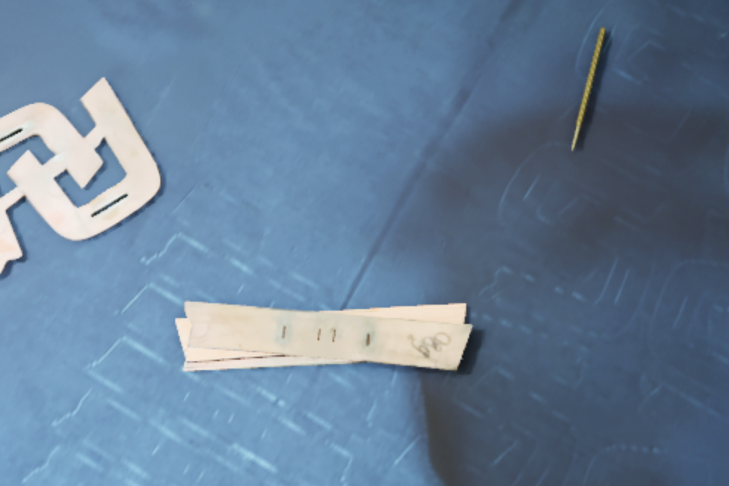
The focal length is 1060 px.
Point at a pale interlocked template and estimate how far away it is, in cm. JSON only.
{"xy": [30, 185], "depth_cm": 73.8}
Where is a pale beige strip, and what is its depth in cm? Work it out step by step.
Position in the image: (233, 364)
Opposite edges: (184, 365), (333, 359)
Size in the image = √((333 − 184)² + (365 − 359)²) = 149 px
True size ≈ 10.1 cm
Depth = focal length × true size ÷ size in the image = 1060 × 10.1 ÷ 149 = 71.9 cm
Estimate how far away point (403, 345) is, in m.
0.72
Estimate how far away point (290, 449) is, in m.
0.70
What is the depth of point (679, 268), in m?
0.75
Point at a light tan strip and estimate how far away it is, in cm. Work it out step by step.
Position in the image: (452, 309)
Opposite edges: (331, 313), (464, 313)
Size in the image = 464 − 331 = 133 px
True size ≈ 9.2 cm
Depth = focal length × true size ÷ size in the image = 1060 × 9.2 ÷ 133 = 73.3 cm
